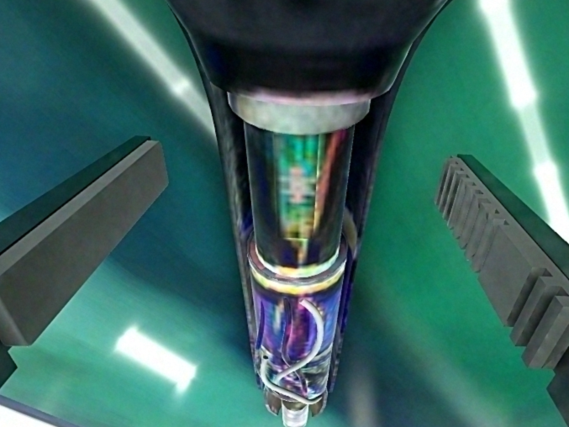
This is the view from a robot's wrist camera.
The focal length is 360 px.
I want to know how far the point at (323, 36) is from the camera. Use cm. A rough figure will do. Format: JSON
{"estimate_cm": 7}

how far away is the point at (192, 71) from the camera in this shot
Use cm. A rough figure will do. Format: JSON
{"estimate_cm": 12}

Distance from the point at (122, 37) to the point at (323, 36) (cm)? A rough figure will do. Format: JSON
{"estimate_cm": 8}

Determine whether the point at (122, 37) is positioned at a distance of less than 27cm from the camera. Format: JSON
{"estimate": true}

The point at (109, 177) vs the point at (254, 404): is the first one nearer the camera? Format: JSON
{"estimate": true}

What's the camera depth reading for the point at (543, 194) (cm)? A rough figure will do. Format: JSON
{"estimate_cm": 14}

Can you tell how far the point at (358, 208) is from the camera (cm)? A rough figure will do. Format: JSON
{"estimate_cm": 12}

